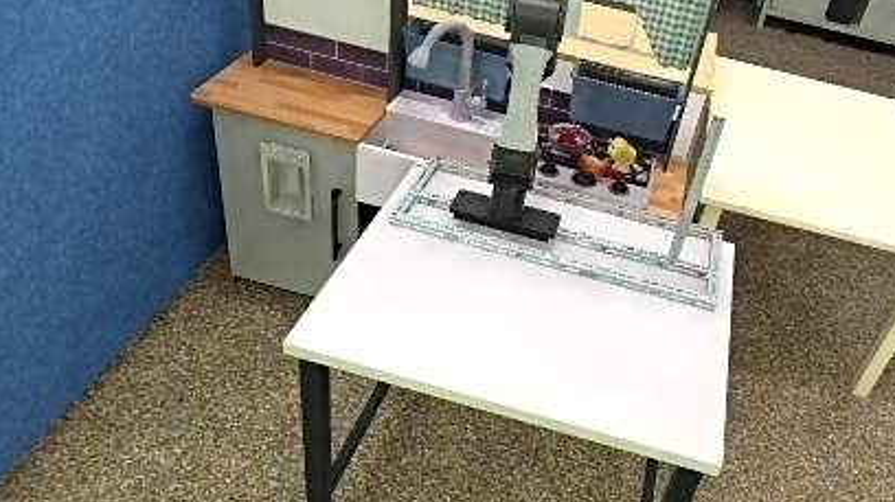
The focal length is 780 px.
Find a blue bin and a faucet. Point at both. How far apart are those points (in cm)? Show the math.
Blue bin: at (646, 117), depth ~ 176.1 cm
Faucet: at (431, 40), depth ~ 164.2 cm
Gap across the image ~ 48.8 cm
Depth gap = 176.1 - 164.2 = 11.9 cm
Straight-line distance = sqrt(gap across the image**2 + depth gap**2) = sqrt(48.8**2 + 11.9**2) = 50.2 cm
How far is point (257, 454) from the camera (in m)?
1.643
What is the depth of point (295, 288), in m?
1.991
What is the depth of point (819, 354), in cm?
221.1
